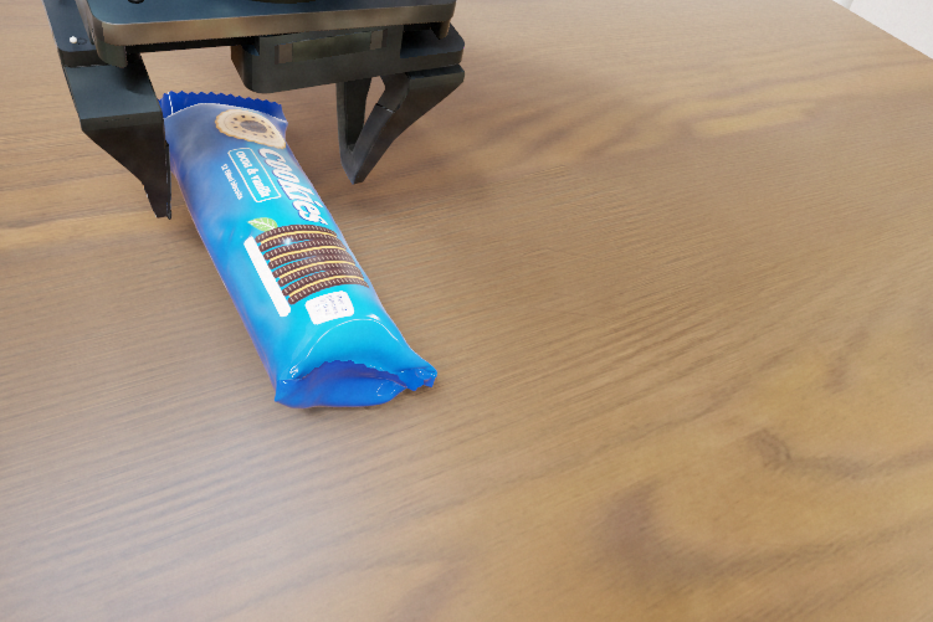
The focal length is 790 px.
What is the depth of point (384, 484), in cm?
25.4
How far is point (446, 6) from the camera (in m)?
0.24
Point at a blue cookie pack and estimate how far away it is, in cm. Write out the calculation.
Position in the image: (292, 253)
Edge pixels: (223, 283), (333, 219)
Size in the image = √((333 − 223)² + (283 − 219)²) = 127 px
Real size ≈ 4.5 cm
Distance from the camera = focal length × real size / size in the image = 790 × 4.5 / 127 = 28.0 cm
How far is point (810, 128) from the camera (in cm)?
50.6
